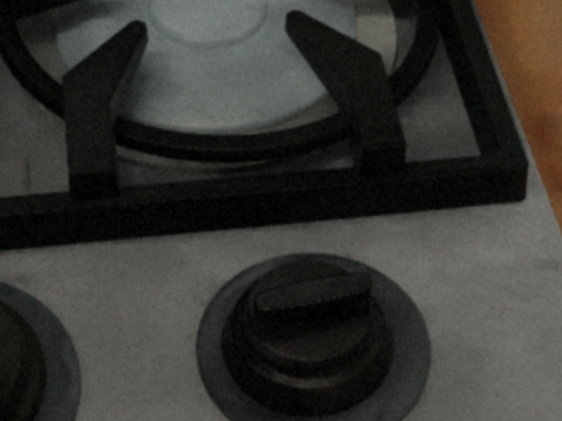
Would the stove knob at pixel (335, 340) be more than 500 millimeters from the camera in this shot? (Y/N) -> N
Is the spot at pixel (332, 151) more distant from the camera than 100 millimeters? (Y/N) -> Y
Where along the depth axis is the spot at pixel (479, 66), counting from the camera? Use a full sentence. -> In this image, the depth of the spot at pixel (479, 66) is roughly 301 millimeters.
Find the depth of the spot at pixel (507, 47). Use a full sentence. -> From the lens, the spot at pixel (507, 47) is about 345 millimeters away.
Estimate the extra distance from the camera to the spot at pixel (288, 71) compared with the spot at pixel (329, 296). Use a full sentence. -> In this image, the spot at pixel (288, 71) is behind the spot at pixel (329, 296) by roughly 64 millimeters.
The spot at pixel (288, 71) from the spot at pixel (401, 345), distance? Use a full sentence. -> From the spot at pixel (288, 71) to the spot at pixel (401, 345) it is 83 millimeters.
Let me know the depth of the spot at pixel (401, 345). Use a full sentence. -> The estimated depth of the spot at pixel (401, 345) from the camera is 257 millimeters.
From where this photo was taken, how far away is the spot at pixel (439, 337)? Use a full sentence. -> The spot at pixel (439, 337) sits 262 millimeters from the camera.
